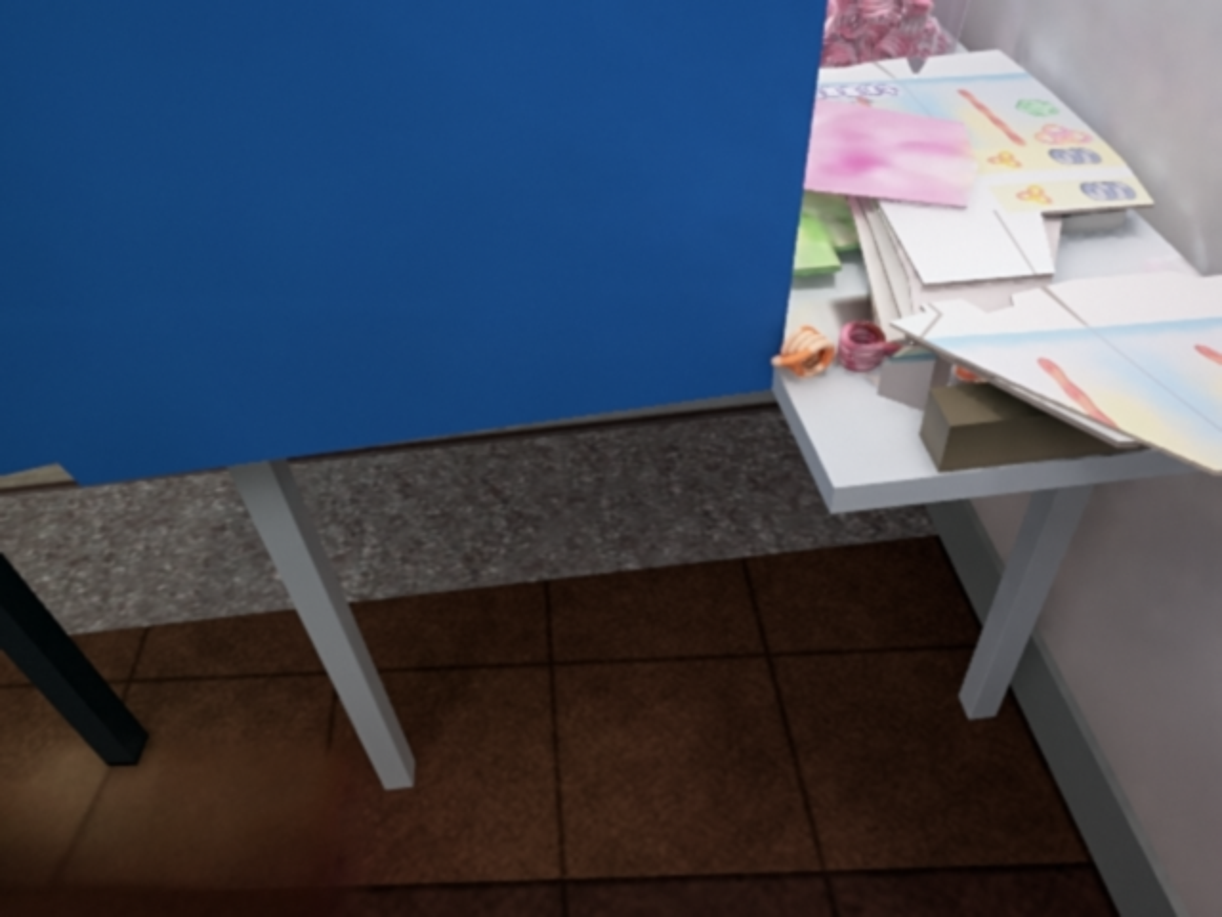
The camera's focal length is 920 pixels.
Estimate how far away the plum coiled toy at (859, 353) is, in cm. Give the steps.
True span ≈ 3.9 cm
Endpoints: (848, 370), (880, 327)
Span in pixels = sqrt((880 - 848)^2 + (370 - 327)^2) = 54 px
Distance from the camera = focal length * true span / span in pixels = 920 * 3.9 / 54 = 66.4 cm
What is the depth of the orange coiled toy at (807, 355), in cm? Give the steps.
True span ≈ 3.8 cm
Endpoints: (785, 340), (825, 368)
Span in pixels = sqrt((825 - 785)^2 + (368 - 340)^2) = 49 px
Distance from the camera = focal length * true span / span in pixels = 920 * 3.8 / 49 = 71.3 cm
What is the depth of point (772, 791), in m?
1.125
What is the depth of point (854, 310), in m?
0.744
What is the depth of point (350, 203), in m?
0.565
